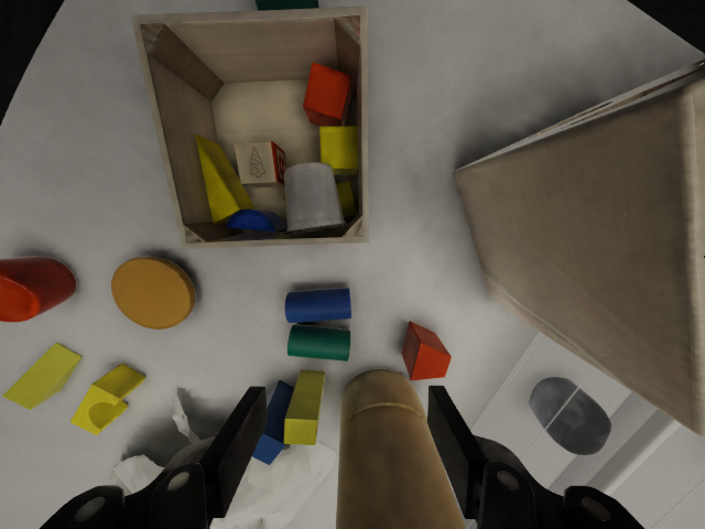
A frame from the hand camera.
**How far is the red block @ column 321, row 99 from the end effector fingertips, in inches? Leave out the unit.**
7.5

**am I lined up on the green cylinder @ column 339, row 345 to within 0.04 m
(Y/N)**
Y.

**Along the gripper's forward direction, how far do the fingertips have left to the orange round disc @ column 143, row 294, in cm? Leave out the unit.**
9.0

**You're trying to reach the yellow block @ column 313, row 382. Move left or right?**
left

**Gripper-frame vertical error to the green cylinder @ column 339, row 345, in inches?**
down by 0.9

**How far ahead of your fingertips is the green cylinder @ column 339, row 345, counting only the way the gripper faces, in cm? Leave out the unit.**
9.0

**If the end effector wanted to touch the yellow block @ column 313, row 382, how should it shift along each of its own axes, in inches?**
left by 1.5, down by 2.8 and forward by 4.1

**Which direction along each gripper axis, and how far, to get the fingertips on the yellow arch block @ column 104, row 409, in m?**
left by 0.271, down by 0.106 and forward by 0.107

